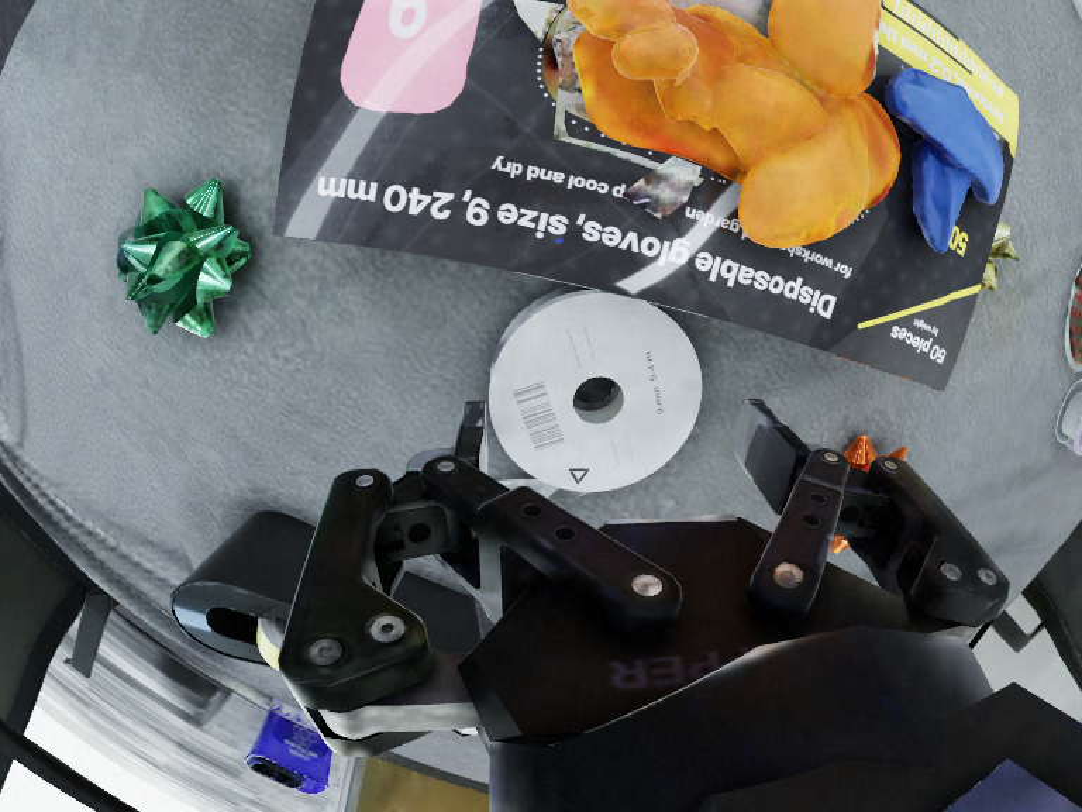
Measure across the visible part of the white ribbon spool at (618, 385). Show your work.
Physical span ≈ 8.2 cm
Edges: (488, 403), (701, 374)
Span in pixels = sqrt((701 - 488)^2 + (403 - 374)^2) = 215 px
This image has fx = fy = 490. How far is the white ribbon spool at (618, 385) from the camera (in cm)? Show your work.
Distance from the camera = focal length * physical span / span in pixels = 490 * 8.2 / 215 = 18.7 cm
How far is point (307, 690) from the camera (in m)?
0.058
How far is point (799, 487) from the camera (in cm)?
9.7
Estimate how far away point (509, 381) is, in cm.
18.0
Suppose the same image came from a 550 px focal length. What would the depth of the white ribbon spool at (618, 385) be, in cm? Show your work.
Distance from the camera = focal length * physical span / span in pixels = 550 * 8.2 / 215 = 21.0 cm
